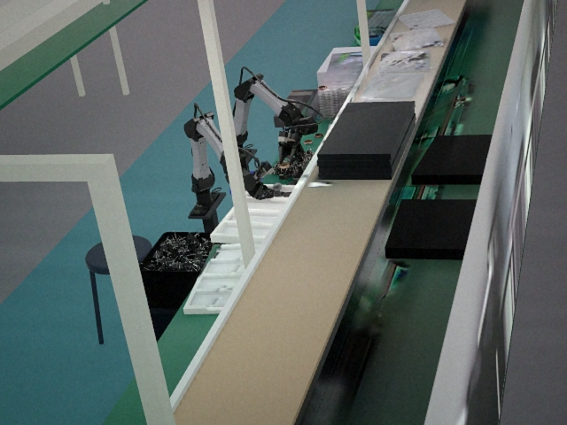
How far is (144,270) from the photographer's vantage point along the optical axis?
13.021ft

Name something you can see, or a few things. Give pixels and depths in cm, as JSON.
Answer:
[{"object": "stool", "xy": [94, 258], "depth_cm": 468.1}]

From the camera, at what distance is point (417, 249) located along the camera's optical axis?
3618 mm

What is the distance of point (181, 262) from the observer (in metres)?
4.016

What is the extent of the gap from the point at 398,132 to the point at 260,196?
0.603m

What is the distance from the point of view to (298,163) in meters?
4.436

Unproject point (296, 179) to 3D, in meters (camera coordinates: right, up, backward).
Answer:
(0.056, 0.144, -4.347)

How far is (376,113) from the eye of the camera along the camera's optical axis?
399.1cm

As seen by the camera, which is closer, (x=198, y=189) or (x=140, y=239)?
(x=198, y=189)

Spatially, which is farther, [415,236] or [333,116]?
[333,116]

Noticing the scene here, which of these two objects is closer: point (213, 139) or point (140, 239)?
point (213, 139)

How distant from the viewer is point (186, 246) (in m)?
4.083

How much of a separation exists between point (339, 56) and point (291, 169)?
1.202 meters

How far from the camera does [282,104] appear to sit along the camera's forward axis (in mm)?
4310

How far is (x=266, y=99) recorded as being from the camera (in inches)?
170.80

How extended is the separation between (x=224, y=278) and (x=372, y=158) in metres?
0.700

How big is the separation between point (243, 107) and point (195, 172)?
1.504 feet

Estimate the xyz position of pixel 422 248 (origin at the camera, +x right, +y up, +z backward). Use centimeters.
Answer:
(50.1, -13.0, -361.3)
